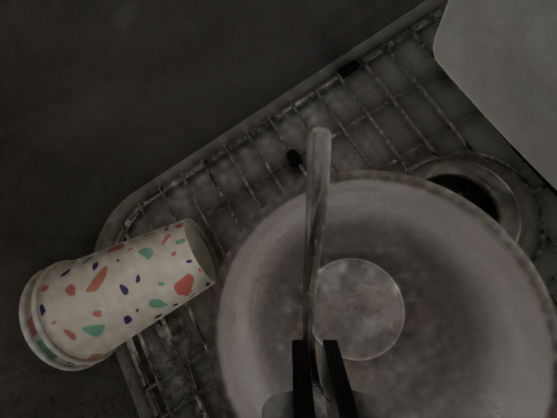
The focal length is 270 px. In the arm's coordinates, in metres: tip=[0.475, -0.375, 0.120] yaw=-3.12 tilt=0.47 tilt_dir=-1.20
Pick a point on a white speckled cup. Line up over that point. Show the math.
White speckled cup: pixel (83, 311)
Where the gripper would land: (318, 310)
Error right in the picture ≈ -0.159 m
Error up in the picture ≈ 0.010 m
Picture right, in the arm's axes = (cos(yaw), sin(yaw)) = (cos(-3.12), sin(-3.12)) = (-1.000, -0.022)
Picture up, in the arm's axes = (-sin(yaw), cos(yaw)) = (0.022, -1.000)
Move = error right × picture right + error up × picture up = -0.159 × (-1.000, -0.022) + 0.010 × (0.022, -1.000) = (0.159, -0.007) m
New position = tip + move = (0.475, -0.375) + (0.159, -0.007) = (0.634, -0.382) m
Length of the move = √(0.159² + (-0.007)²) = 0.159 m
Already lined up (within 0.02 m)? 0.159 ≥ 0.02, so no
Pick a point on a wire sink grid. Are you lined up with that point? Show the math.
Wire sink grid: pixel (291, 157)
Where the gripper would land: (318, 310)
Error right in the picture ≈ -0.021 m
Error up in the picture ≈ 0.140 m
Picture right, in the arm's axes = (cos(yaw), sin(yaw)) = (cos(-3.12), sin(-3.12)) = (-1.000, -0.022)
Picture up, in the arm's axes = (-sin(yaw), cos(yaw)) = (0.022, -1.000)
Move = error right × picture right + error up × picture up = -0.021 × (-1.000, -0.022) + 0.140 × (0.022, -1.000) = (0.024, -0.140) m
New position = tip + move = (0.475, -0.375) + (0.024, -0.140) = (0.499, -0.515) m
Length of the move = √(0.024² + (-0.140)²) = 0.142 m
Lined up (within 0.02 m)? 0.142 ≥ 0.02, so no
